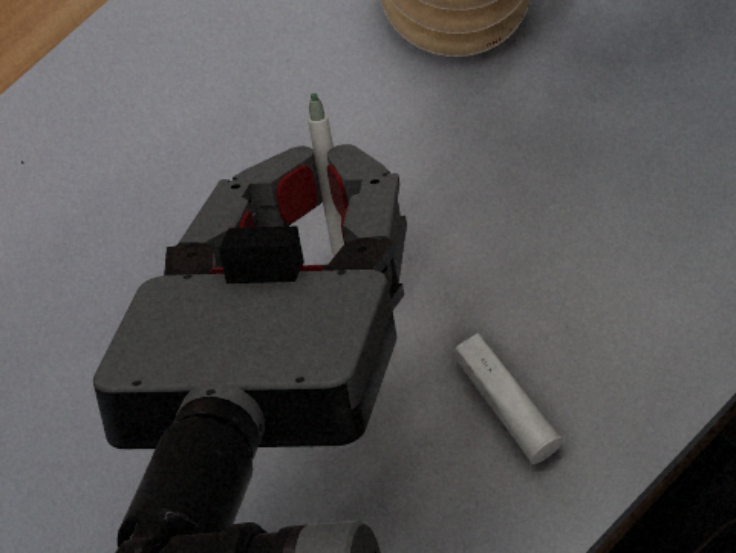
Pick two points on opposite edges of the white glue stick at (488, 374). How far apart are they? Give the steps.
Actual span ≈ 6.5 cm
Endpoints: (462, 341), (523, 419)
Span in the image = √((523 − 462)² + (419 − 341)²) = 99 px
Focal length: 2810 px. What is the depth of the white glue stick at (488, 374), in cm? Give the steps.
Depth = focal length × actual span ÷ span in the image = 2810 × 6.5 ÷ 99 = 184.5 cm
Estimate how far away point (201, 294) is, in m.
1.563
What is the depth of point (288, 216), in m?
1.689
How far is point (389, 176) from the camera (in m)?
1.658
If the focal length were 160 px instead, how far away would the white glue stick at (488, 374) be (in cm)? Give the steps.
Depth = focal length × actual span ÷ span in the image = 160 × 6.5 ÷ 99 = 10.5 cm
